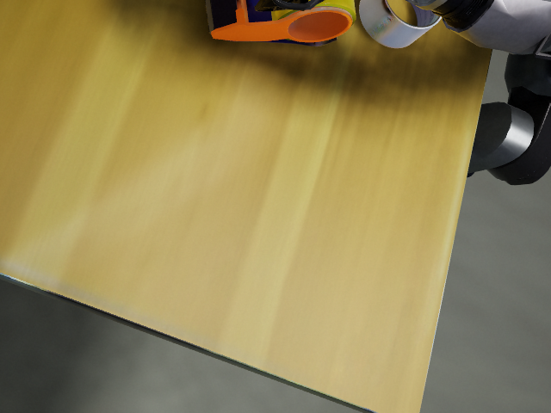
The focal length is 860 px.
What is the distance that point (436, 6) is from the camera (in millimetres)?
741

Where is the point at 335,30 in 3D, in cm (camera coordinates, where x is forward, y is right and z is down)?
(96.1, 6.7, -19.6)

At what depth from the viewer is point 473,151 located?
3.891 feet

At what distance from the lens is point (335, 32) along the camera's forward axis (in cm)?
96.1

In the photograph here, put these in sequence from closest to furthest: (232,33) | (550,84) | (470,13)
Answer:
(470,13)
(232,33)
(550,84)

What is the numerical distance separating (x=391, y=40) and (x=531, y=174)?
331 mm

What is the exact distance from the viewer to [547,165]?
120.7cm

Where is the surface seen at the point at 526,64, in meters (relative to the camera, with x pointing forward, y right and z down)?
(1.178, 0.344, -0.195)

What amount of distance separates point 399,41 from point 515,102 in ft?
0.935

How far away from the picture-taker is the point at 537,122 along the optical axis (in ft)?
3.869

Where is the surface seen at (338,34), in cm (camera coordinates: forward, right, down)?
(95.9, 7.0, -19.1)

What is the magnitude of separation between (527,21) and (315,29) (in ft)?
0.895

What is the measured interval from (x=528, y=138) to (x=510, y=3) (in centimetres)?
44.5

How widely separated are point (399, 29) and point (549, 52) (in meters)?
0.284

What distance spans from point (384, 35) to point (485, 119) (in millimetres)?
259

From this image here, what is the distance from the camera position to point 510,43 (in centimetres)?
78.5

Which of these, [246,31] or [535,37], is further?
[246,31]

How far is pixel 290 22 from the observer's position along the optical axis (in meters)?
0.913

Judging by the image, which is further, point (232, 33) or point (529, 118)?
point (529, 118)

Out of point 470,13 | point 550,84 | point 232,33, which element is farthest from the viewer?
point 550,84

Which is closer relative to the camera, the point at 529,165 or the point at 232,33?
the point at 232,33

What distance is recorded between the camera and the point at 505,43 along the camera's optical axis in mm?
785

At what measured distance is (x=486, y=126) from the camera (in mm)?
1183
